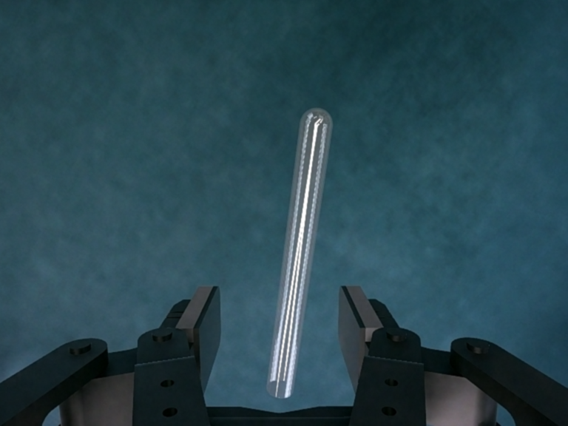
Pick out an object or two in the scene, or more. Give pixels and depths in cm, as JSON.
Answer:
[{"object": "empty glass test tube", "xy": [301, 253], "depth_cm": 27.6}]

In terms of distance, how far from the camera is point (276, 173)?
0.925ft

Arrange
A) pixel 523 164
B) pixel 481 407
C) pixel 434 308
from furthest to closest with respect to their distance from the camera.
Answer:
pixel 434 308 > pixel 523 164 > pixel 481 407

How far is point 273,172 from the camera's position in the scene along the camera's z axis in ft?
0.925

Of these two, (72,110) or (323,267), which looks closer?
(72,110)

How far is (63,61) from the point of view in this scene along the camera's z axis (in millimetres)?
261

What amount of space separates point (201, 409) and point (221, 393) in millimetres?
277

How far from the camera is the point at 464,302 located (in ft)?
1.021

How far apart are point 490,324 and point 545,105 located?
15.4 centimetres

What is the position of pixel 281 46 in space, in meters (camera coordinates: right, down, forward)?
(-0.002, -0.099, 0.260)

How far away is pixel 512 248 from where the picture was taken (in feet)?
0.984

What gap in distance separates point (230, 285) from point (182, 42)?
0.524ft

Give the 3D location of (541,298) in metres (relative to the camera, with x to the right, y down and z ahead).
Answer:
(0.183, 0.061, 0.311)

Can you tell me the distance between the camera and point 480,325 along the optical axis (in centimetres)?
31.7

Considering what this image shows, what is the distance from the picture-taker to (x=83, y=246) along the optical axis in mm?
295

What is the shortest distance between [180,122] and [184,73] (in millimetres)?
29

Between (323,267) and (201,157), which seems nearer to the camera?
(201,157)

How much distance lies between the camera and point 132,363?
0.356 feet
